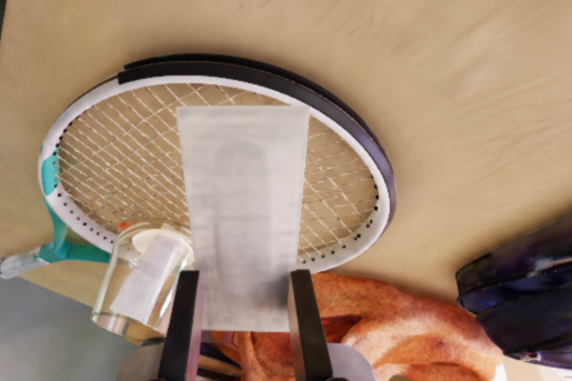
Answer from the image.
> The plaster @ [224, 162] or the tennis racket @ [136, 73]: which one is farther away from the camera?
the tennis racket
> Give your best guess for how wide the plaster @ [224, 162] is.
3.6 centimeters
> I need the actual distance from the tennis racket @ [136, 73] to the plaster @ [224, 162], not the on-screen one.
13.5 centimeters
